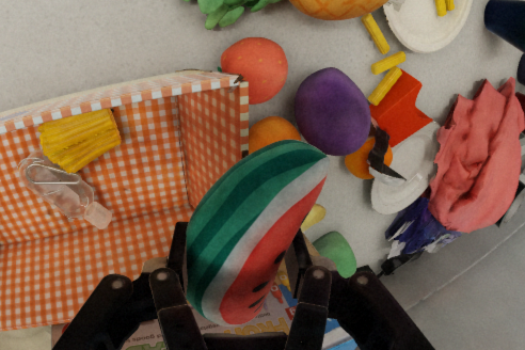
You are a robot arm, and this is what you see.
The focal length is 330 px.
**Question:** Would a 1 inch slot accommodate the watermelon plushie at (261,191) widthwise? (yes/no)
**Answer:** no

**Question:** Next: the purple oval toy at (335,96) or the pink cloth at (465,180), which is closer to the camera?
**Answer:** purple oval toy

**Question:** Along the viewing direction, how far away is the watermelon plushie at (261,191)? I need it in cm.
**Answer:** 13.0

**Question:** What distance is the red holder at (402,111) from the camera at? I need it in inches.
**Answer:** 12.9

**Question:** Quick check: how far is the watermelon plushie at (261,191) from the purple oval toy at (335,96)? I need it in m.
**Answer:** 0.161

